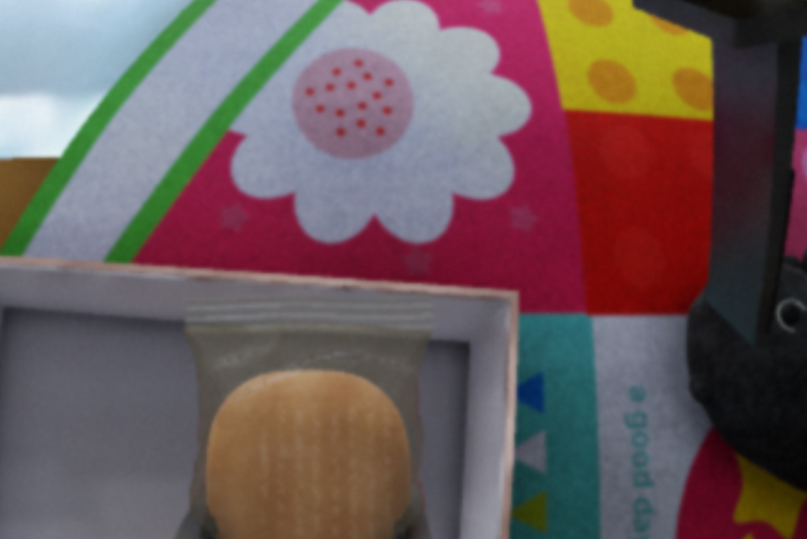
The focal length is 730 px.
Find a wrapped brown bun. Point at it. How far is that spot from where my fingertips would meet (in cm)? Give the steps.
Where the fingertips would meet: at (309, 529), depth: about 16.9 cm
Wrapped brown bun: at (348, 446), depth: about 15.0 cm
Ahead = object depth - fingertip depth = 15.0 - 16.9 = -1.9 cm
Right of the fingertips: about 0.9 cm
Down from the fingertips: about -2.5 cm
Straight-line distance = sqrt(ahead^2 + right^2 + down^2) = sqrt((-1.9)^2 + 0.9^2 + (-2.5)^2) = 3.3 cm
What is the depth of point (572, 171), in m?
0.28
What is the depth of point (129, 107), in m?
0.29
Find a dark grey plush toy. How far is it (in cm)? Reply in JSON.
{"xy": [783, 382], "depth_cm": 21.2}
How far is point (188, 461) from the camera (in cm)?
25.2
